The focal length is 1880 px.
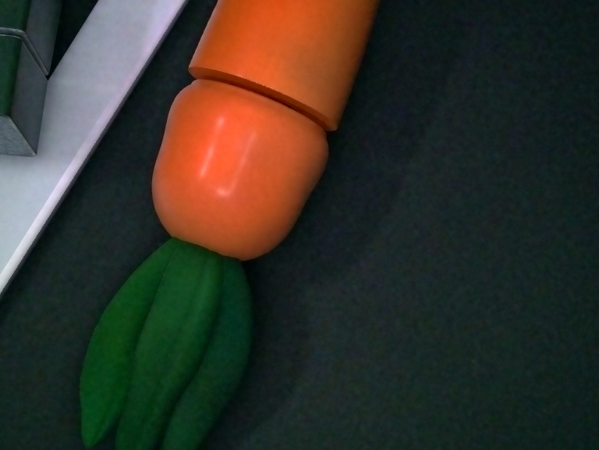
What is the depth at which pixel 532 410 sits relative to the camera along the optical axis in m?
0.46

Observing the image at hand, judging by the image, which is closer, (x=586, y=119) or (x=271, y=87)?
(x=271, y=87)

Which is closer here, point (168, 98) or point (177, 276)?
point (177, 276)

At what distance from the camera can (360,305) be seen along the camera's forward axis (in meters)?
0.47

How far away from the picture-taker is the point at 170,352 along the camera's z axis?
44.6 cm

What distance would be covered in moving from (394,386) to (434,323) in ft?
0.06

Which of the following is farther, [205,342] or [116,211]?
[116,211]

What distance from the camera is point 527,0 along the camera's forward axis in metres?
0.48

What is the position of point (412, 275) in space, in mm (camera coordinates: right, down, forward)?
(28, 13, 470)

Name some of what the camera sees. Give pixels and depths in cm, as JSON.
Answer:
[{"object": "orange toy carrot", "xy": [165, 315], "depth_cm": 44.4}]

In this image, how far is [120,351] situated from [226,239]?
37 mm

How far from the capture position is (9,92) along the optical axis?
0.44 metres

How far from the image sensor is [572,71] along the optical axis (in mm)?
480

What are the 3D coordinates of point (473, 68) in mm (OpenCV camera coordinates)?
(45, -40, 482)

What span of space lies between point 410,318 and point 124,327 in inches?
2.83

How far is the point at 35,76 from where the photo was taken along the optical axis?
1.524ft

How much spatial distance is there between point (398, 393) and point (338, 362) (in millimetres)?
17

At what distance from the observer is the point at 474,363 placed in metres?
0.46
